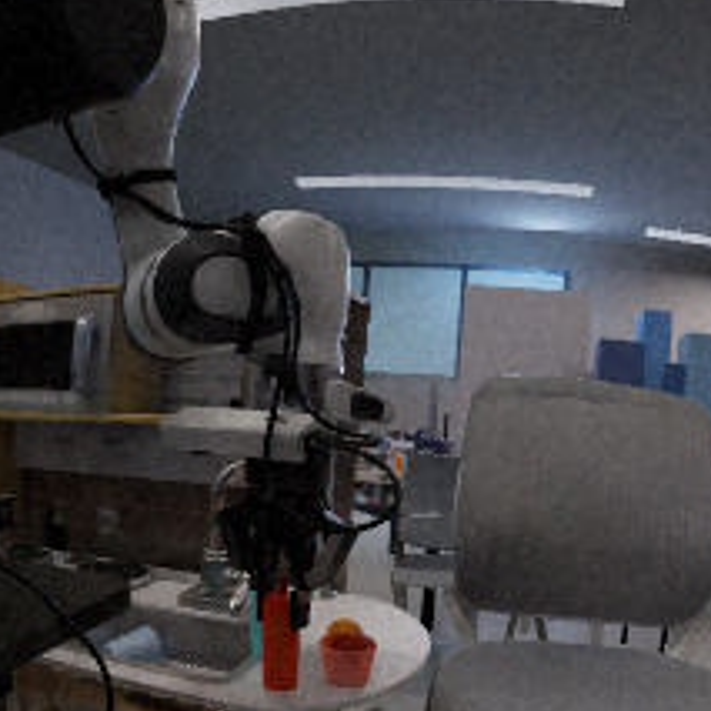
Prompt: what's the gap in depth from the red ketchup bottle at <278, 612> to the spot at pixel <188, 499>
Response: 43.3 cm

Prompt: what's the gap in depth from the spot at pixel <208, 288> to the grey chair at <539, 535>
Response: 49.2 cm

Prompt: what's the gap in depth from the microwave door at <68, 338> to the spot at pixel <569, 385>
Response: 23.3 cm

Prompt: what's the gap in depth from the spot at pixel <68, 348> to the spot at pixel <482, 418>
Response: 16.4 cm

